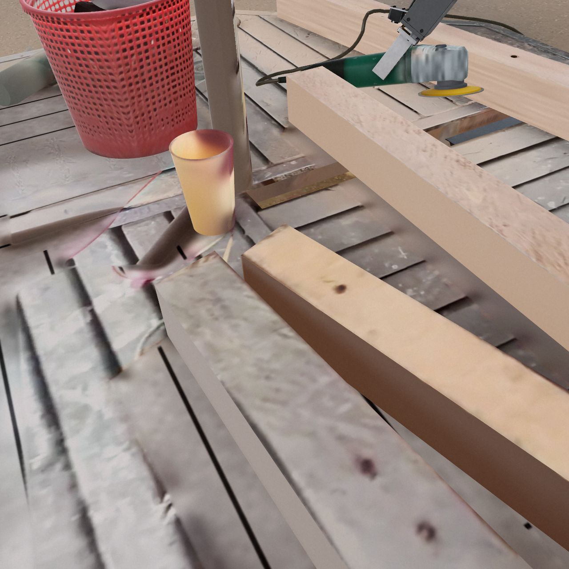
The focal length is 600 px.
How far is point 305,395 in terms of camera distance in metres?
0.497

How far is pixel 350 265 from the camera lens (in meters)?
0.618

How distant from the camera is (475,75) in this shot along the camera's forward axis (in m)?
1.033

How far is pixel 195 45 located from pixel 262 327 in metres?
0.963

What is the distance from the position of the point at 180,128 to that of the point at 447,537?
769 mm

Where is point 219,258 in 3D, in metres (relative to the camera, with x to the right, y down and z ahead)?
(-0.069, -0.028, 0.642)

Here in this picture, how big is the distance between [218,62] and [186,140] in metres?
0.105

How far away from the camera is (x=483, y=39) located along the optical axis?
1059mm

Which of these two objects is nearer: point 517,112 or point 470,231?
point 470,231

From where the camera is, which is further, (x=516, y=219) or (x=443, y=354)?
(x=516, y=219)

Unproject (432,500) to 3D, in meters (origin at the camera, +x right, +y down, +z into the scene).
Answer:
(0.104, 0.151, 0.422)

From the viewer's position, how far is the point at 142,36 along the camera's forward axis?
84.7cm

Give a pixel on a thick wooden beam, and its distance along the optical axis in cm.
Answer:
(351, 126), 85.2 cm

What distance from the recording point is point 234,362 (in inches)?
20.83

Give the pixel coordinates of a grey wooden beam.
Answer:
(302, 449)

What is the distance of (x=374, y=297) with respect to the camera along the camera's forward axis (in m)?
0.580

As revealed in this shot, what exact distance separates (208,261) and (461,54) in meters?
0.596

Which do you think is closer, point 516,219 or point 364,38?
point 516,219

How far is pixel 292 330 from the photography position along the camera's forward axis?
55.5 centimetres
